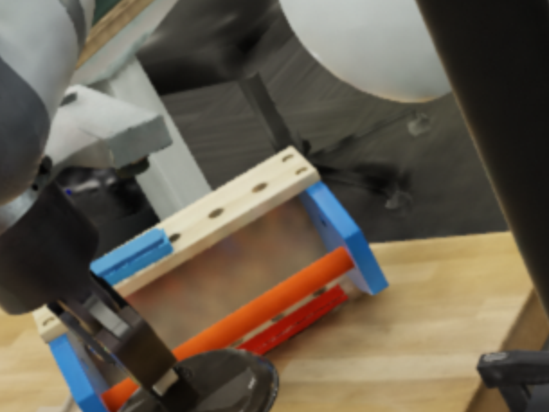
Prompt: Need depth of the blue toy brick at (161, 245) from the camera.
Response: Depth: 1110 mm.

Prompt: Along the viewing direction, how far away is point (411, 346)?
Response: Somewhere near 1072 mm.

Prompt: i need the depth for point (233, 261)
Response: 1194 mm.

Prompt: Is point (506, 101) farther from the camera than point (360, 391), or is it the other way around?
Response: Looks like point (360, 391).

